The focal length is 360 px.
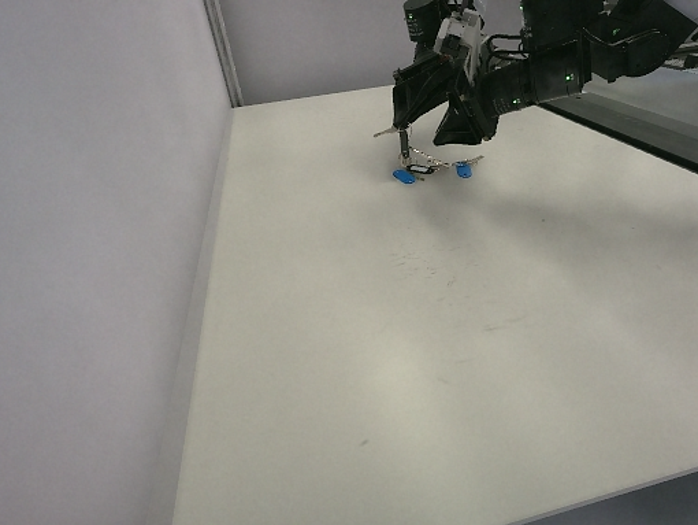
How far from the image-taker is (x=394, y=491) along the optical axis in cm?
24.3

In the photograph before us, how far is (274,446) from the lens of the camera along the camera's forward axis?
0.27 m

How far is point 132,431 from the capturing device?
247mm

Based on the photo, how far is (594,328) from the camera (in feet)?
1.10

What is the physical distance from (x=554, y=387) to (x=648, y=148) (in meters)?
0.59

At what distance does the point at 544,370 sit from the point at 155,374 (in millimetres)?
320

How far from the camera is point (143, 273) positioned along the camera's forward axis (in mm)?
309

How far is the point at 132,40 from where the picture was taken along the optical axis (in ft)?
1.28

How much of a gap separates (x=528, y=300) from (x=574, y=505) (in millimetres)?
183

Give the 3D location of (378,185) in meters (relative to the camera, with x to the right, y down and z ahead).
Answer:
(0.048, -0.125, 0.595)

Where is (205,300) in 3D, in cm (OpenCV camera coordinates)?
(-16.1, 4.3, 41.0)

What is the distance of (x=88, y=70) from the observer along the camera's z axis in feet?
0.93

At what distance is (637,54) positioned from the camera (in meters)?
0.38

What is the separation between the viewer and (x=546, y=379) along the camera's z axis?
0.30m

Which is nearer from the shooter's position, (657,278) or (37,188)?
(37,188)

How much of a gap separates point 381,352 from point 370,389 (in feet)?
0.13

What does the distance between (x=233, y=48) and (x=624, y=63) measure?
3.212 ft

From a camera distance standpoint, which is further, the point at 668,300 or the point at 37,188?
the point at 668,300

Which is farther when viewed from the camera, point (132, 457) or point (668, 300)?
point (668, 300)

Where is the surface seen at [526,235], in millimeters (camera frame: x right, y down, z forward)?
(221, -34, 455)

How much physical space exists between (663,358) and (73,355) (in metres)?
0.43

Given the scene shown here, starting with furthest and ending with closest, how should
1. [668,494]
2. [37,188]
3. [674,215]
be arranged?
[674,215]
[668,494]
[37,188]

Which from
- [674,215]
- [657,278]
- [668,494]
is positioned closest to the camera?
[668,494]
